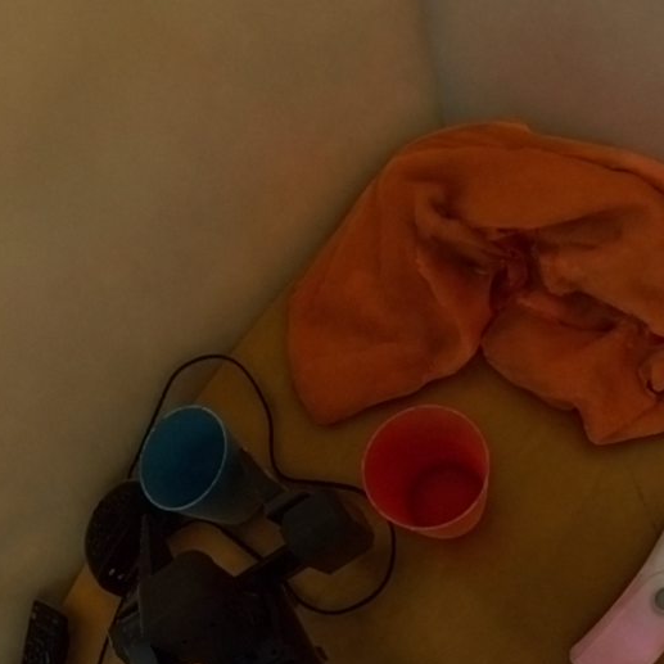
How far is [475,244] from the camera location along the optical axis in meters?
0.345

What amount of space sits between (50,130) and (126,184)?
7.8 cm

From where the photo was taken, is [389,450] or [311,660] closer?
[311,660]

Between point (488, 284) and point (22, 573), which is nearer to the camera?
point (488, 284)

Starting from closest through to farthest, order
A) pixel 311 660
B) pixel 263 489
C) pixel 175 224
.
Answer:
1. pixel 311 660
2. pixel 263 489
3. pixel 175 224

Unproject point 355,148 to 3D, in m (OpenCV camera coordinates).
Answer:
(0.019, -0.200, 0.558)

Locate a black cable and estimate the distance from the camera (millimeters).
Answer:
[270,442], 432 millimeters

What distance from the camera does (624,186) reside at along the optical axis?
30.2 cm

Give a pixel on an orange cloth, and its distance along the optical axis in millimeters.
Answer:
(393,297), 392 millimeters

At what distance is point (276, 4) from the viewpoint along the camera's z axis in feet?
1.308

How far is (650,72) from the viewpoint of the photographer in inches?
15.58

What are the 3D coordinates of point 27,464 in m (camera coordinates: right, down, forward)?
(-0.260, 0.099, 0.387)

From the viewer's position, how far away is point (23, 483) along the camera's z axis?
38.8 cm

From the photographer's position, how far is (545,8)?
425 mm

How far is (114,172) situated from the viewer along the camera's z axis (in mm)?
367

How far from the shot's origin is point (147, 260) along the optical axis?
42.1 cm

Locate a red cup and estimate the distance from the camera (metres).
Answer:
(418,468), 0.369 metres

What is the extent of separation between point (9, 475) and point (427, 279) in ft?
1.201

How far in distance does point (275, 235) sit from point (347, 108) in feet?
0.496

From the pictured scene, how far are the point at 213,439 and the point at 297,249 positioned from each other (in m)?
0.230

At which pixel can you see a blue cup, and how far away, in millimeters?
(212, 489), 337 millimeters
